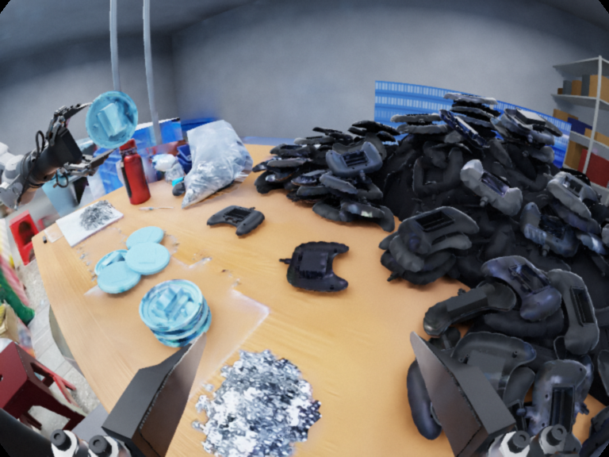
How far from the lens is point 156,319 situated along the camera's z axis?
0.271 m

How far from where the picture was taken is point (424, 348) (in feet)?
0.274

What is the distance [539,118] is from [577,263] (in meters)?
0.267

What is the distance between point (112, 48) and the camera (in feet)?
1.888

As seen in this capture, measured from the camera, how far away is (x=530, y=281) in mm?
243

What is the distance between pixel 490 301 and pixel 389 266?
0.174 m

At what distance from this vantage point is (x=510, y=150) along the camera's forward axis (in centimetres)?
35.9

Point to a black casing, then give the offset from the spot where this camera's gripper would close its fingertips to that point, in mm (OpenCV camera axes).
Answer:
(372, 126), offset (166, -297, 483)

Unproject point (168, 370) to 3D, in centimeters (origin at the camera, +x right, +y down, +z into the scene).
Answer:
(-4.4, 4.6, 6.6)

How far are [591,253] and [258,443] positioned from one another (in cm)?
50.9

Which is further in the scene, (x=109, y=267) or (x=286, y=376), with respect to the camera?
(x=109, y=267)

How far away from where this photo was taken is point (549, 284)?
0.220m

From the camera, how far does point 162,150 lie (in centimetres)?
82.4

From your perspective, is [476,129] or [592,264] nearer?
[592,264]

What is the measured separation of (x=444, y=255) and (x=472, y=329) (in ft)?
0.387

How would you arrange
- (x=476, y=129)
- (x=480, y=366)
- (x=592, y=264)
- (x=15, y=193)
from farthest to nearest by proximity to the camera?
(x=476, y=129) → (x=15, y=193) → (x=592, y=264) → (x=480, y=366)

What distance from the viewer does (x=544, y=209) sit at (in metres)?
0.320

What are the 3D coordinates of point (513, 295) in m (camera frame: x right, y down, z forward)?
(0.245, 0.079, 0.224)
